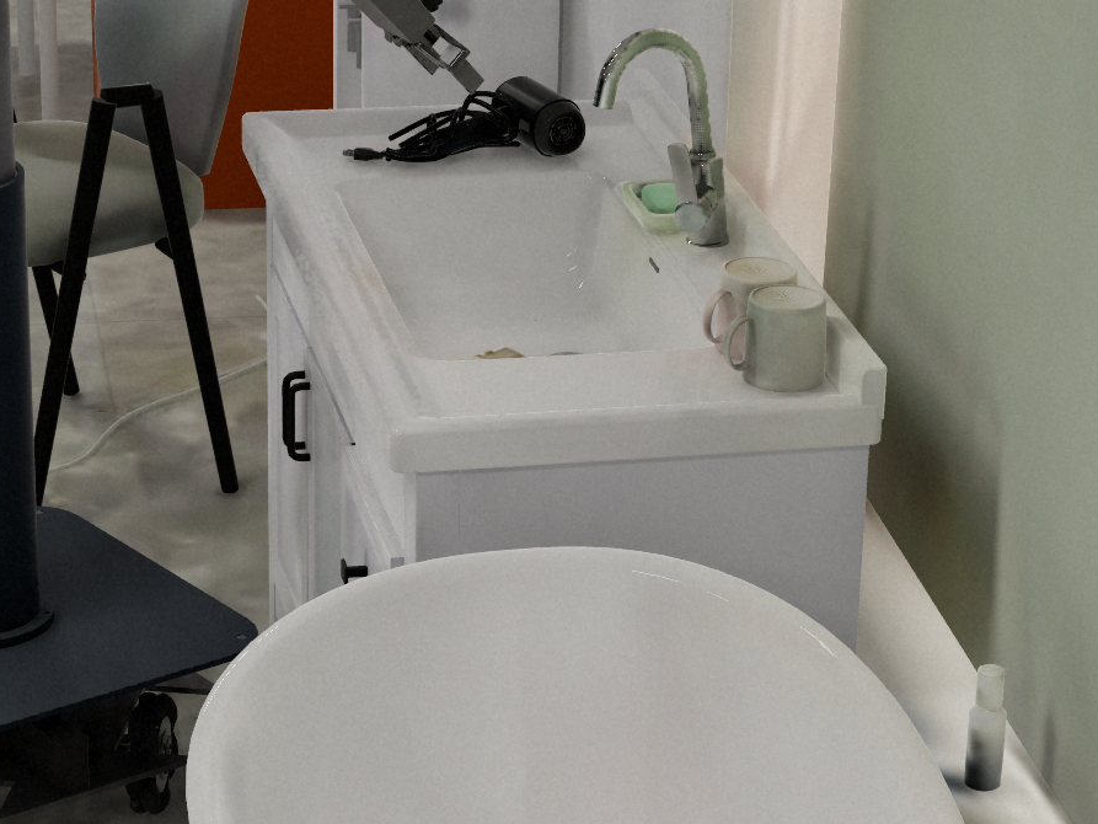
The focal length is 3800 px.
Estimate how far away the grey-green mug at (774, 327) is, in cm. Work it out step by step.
True size ≈ 11.7 cm
Endpoints: (774, 284), (774, 392)
Size in the image = 392 - 284 = 108 px
Depth = focal length * true size / size in the image = 3800 * 11.7 / 108 = 411.7 cm
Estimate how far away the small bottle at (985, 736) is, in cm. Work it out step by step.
True size ≈ 13.2 cm
Endpoints: (981, 792), (992, 664)
Size in the image = sqrt((992 - 981)^2 + (792 - 664)^2) = 128 px
Depth = focal length * true size / size in the image = 3800 * 13.2 / 128 = 391.9 cm
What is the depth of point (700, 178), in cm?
423.6
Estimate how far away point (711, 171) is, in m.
4.234
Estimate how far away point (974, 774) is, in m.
3.767
